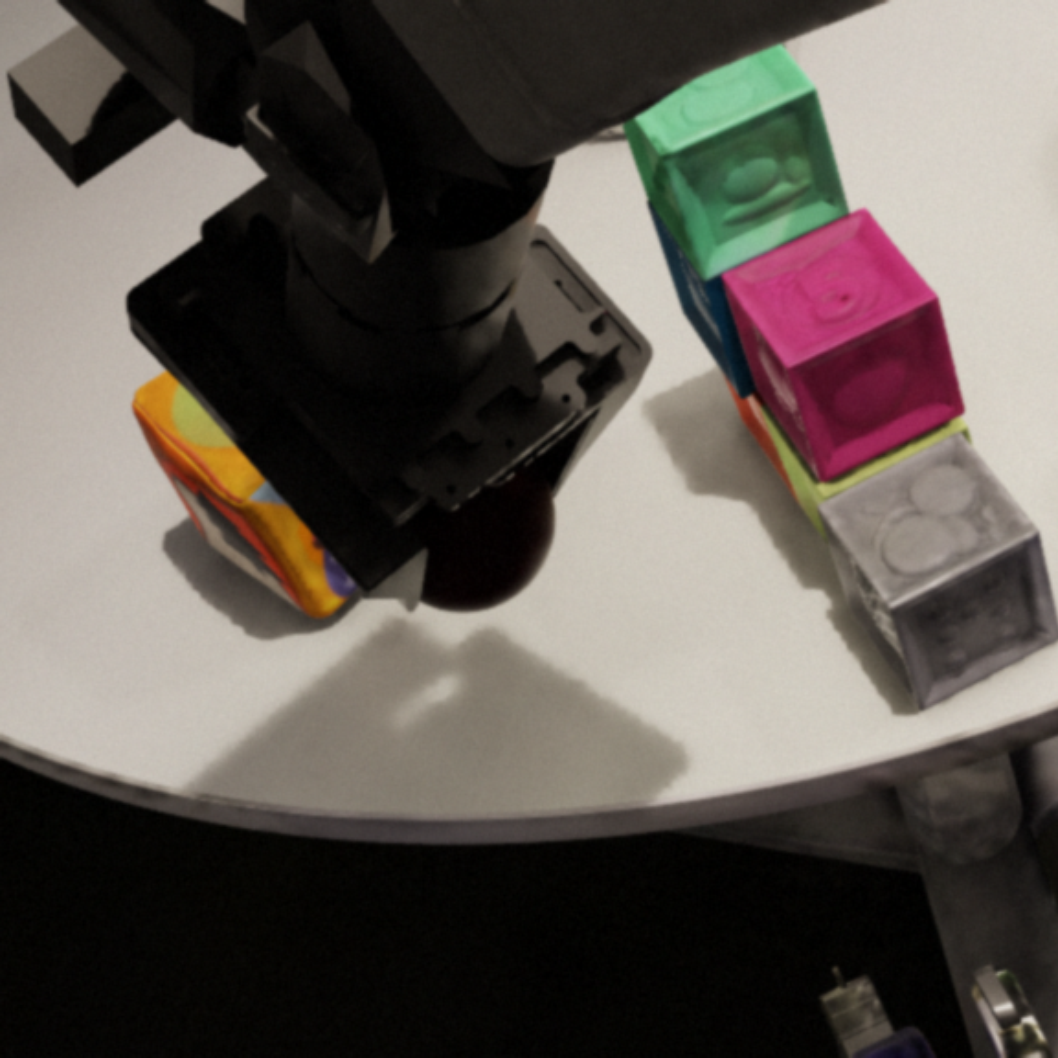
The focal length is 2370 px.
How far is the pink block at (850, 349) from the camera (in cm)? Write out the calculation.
True span ≈ 7.5 cm
Edge pixels: (798, 238), (896, 446)
Span in pixels = sqrt((896 - 798)^2 + (446 - 238)^2) = 230 px
Depth = focal length * true span / span in pixels = 2370 * 7.5 / 230 = 77.3 cm
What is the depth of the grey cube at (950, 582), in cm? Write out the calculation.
True span ≈ 7.6 cm
Edge pixels: (890, 466), (997, 672)
Span in pixels = sqrt((997 - 890)^2 + (672 - 466)^2) = 232 px
Depth = focal length * true span / span in pixels = 2370 * 7.6 / 232 = 77.6 cm
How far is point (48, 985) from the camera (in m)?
1.73
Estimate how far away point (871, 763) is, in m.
0.76
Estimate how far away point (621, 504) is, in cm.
87.1
